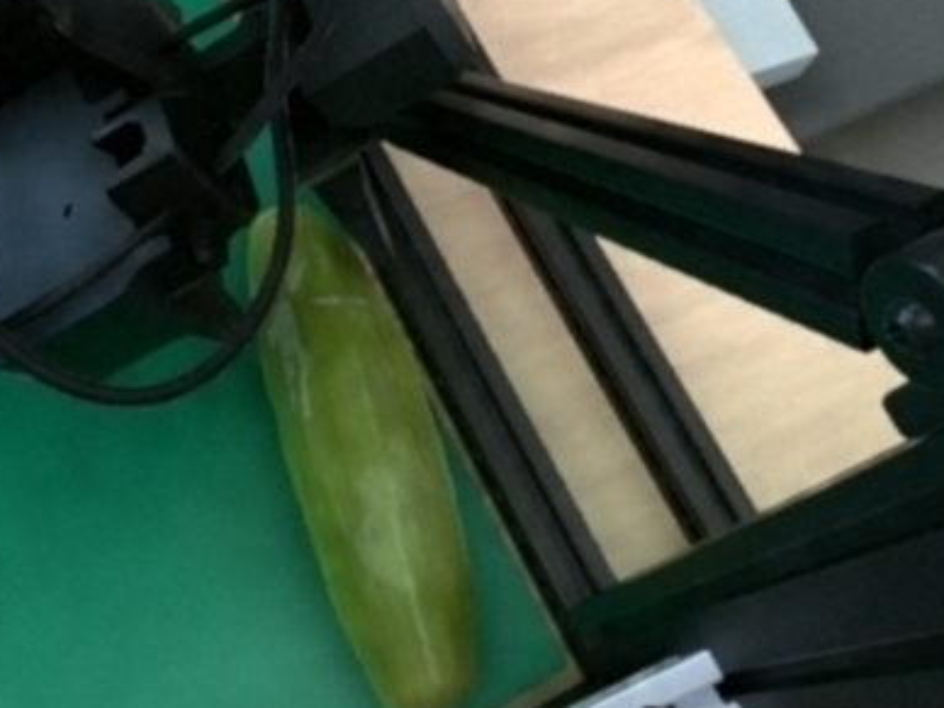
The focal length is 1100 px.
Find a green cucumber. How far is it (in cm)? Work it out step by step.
Pixel: (373, 390)
Endpoints: (294, 485), (440, 439)
Size in the image = √((440 − 294)² + (485 − 439)²) = 153 px
Real size ≈ 4.5 cm
Distance from the camera = focal length × real size / size in the image = 1100 × 4.5 / 153 = 32.4 cm
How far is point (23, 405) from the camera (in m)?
0.351
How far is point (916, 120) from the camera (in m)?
1.433
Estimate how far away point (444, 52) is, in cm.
26.0
